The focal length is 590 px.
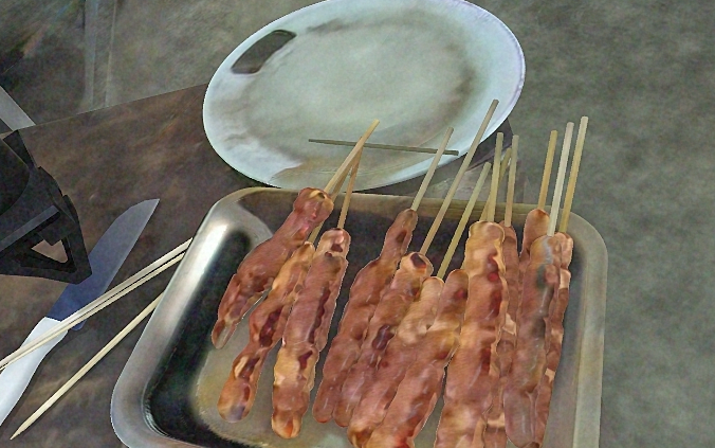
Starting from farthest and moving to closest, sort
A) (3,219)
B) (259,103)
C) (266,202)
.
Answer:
(259,103)
(266,202)
(3,219)

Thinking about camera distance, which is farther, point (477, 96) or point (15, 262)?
point (477, 96)

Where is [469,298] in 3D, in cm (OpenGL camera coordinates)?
(6.8, -4.5, -37.4)

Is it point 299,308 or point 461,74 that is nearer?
point 299,308

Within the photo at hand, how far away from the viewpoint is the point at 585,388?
331 millimetres

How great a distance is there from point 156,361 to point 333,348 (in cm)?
12.8

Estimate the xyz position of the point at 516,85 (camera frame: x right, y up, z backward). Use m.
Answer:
(0.131, 0.116, -0.511)

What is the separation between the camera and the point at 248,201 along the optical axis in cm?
47.8

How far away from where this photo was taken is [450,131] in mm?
447

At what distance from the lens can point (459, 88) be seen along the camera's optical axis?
54.4 cm

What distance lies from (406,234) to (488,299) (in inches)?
3.09

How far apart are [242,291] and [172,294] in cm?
5.3

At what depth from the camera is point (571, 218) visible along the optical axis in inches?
15.72

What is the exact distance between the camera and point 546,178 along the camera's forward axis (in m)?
0.407

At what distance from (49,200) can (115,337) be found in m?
0.159

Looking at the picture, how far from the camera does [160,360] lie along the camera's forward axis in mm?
412

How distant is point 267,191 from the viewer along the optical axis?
0.475 m

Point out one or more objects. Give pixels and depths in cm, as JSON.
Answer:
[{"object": "meat skewer", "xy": [289, 238], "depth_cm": 42.7}]
